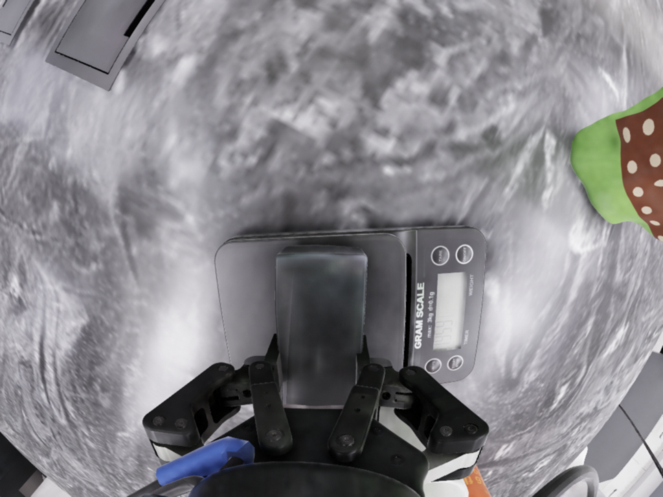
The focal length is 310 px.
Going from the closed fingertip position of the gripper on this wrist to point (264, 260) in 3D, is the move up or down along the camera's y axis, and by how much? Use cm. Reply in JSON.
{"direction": "up", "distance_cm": 5.7}

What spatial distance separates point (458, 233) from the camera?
0.207 meters

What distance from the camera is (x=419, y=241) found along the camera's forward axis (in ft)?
0.682

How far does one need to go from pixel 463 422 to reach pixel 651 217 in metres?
0.234

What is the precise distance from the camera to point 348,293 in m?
0.160

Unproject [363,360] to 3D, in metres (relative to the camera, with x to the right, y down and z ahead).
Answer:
(0.017, 0.060, 0.158)

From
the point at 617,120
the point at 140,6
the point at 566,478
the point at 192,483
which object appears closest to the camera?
the point at 566,478

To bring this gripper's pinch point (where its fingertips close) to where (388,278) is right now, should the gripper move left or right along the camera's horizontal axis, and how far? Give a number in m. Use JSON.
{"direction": "right", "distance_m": 0.044}

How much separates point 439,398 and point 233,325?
0.144 meters

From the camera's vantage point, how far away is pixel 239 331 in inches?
8.04

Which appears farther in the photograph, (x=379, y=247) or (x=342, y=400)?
(x=379, y=247)

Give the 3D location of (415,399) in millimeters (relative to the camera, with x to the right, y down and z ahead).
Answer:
(43, 76, 139)

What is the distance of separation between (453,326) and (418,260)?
2.51 inches

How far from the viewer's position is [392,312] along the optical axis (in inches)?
7.95

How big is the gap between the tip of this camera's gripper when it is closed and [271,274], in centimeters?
5.8

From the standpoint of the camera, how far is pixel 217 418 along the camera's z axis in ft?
0.430

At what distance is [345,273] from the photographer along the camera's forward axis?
0.518ft

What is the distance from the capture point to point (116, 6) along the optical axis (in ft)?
0.592

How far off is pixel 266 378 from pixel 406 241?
126 mm

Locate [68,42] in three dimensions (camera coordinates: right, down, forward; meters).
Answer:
(-0.271, -0.213, 0.184)

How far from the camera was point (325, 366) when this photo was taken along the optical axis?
167mm

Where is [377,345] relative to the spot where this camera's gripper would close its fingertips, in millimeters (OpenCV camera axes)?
(39, 2, 11)

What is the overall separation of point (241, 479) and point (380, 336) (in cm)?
15.9

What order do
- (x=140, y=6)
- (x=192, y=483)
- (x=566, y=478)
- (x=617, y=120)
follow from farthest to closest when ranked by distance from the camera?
(x=140, y=6)
(x=617, y=120)
(x=192, y=483)
(x=566, y=478)

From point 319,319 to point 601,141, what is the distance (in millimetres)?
256

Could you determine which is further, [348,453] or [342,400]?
[342,400]

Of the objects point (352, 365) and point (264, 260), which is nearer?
point (352, 365)
